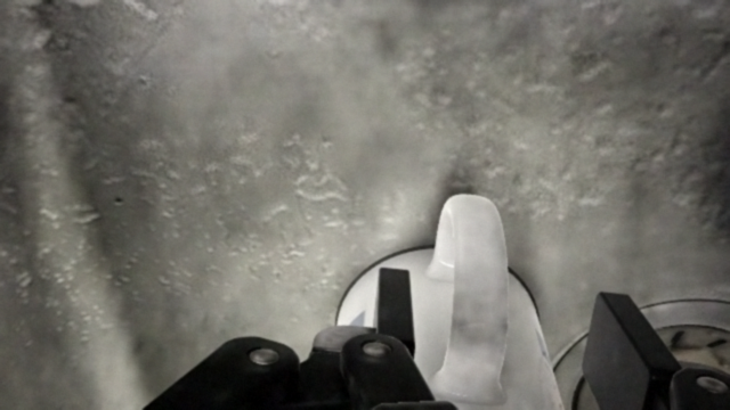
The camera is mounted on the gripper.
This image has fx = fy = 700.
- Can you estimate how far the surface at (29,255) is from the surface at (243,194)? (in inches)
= 3.4
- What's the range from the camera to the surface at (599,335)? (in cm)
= 15.6
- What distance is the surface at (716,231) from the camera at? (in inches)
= 10.0
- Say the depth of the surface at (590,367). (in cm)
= 16.0
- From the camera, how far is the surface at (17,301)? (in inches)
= 10.4
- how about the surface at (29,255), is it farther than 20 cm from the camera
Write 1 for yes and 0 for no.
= 1
